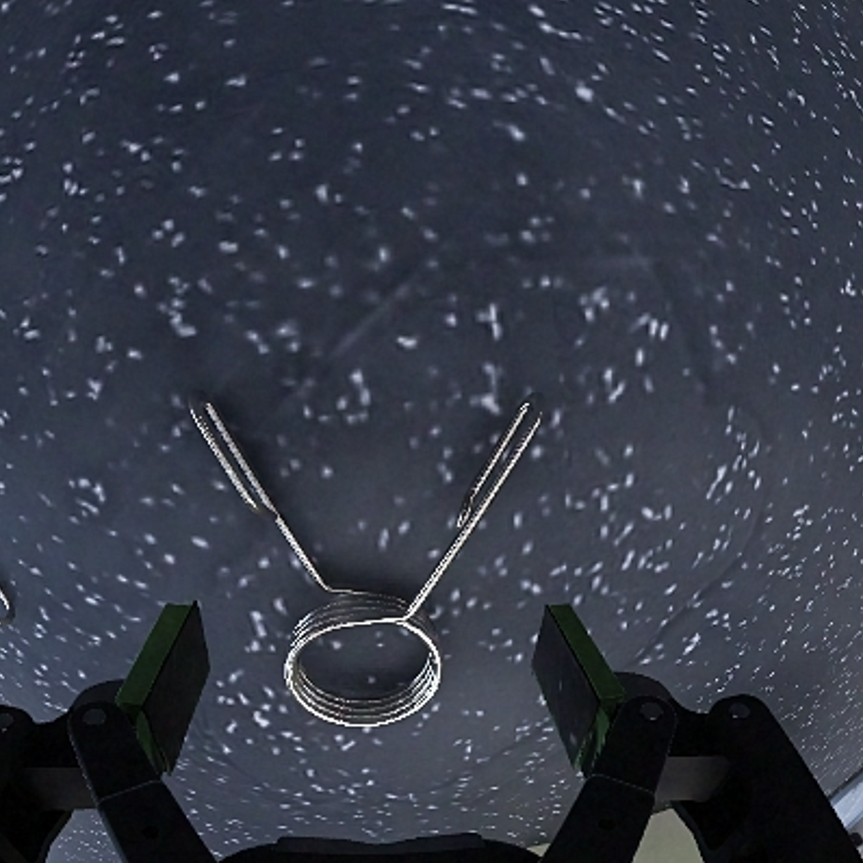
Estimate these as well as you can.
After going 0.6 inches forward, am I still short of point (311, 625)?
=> yep
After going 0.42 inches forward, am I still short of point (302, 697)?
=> yep
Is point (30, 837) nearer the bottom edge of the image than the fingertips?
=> Yep.
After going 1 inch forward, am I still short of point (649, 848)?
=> nope
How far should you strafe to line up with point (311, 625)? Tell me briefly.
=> Estimate: 0.8 inches to the left.
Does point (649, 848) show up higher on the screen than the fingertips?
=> Nope.
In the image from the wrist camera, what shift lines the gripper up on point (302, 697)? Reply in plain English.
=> Needs 1.0 inches to the left and 2.3 inches down to point at point (302, 697).
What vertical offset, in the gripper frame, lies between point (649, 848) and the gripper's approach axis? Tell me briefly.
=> Estimate: 9.2 inches down.
